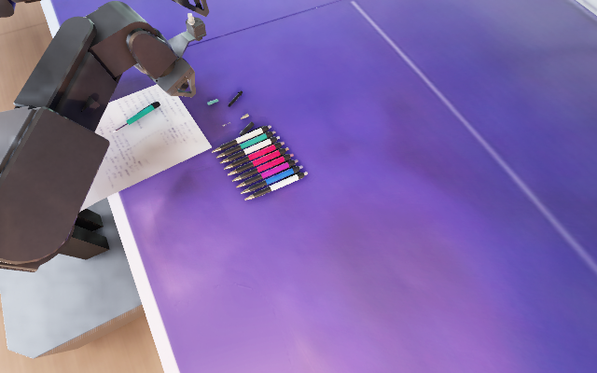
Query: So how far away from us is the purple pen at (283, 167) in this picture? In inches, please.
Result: 23
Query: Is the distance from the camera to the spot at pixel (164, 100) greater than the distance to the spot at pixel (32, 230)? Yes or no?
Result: Yes.
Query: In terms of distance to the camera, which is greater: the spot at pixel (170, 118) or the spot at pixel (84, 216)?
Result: spot at pixel (84, 216)
